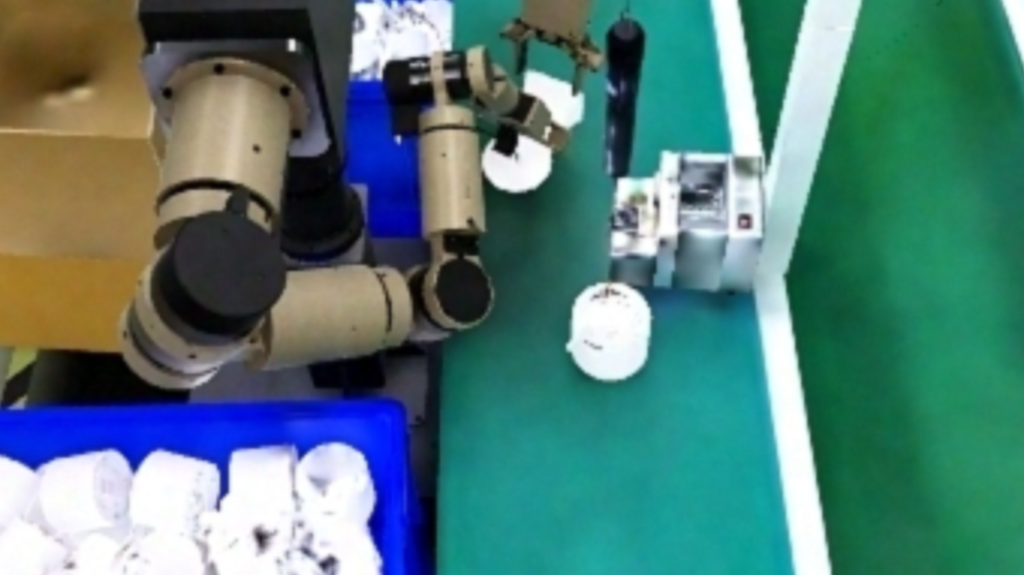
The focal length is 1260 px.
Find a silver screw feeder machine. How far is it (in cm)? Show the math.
Location: (697, 248)
Edges: (680, 288), (692, 153)
Apparent span = √((692 - 680)² + (288 - 153)²) = 136 px
Physical span ≈ 17.7 cm
Depth = focal length · physical span / apparent span = 1260 · 17.7 / 136 = 164.0 cm
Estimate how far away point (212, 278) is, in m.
1.107
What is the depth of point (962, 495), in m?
1.502
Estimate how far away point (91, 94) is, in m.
2.455
